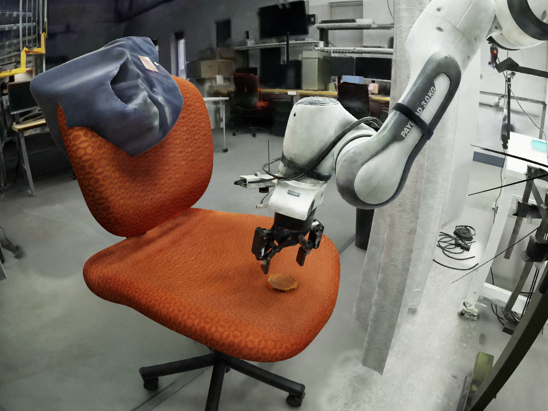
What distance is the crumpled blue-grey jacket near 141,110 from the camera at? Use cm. 53.5 centimetres
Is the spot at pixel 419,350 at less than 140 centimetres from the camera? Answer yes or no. yes
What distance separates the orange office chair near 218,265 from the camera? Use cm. 75.1 centimetres
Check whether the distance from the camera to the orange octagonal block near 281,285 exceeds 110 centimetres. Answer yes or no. no
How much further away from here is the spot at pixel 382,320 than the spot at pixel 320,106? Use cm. 46.6 centimetres
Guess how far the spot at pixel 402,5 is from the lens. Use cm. 62.6 centimetres
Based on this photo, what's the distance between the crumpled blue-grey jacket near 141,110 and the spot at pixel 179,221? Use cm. 45.4 centimetres
